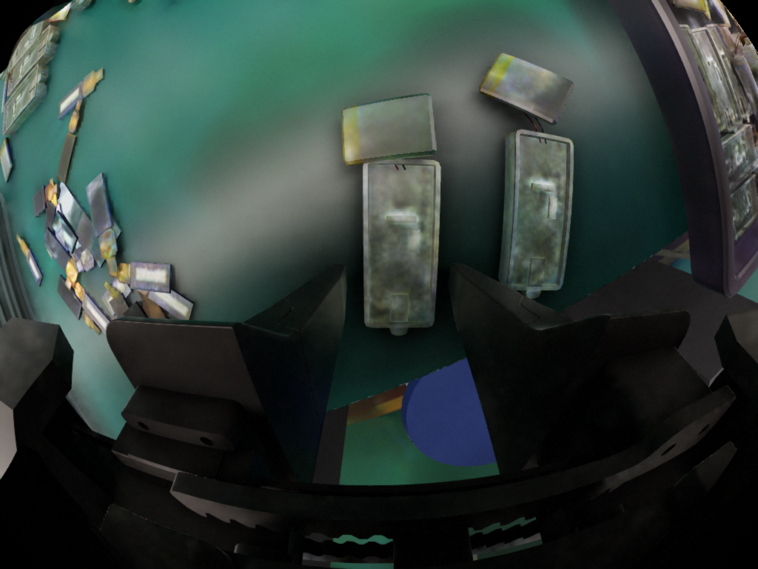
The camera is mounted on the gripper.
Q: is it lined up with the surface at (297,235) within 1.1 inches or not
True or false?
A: False
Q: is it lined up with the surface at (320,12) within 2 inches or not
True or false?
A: False
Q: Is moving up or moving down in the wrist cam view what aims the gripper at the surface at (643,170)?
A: Up
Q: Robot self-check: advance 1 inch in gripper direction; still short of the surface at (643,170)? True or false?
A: False
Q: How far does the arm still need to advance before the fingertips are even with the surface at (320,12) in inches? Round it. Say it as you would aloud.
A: One inch
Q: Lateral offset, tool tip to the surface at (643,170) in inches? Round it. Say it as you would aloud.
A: Right: five inches
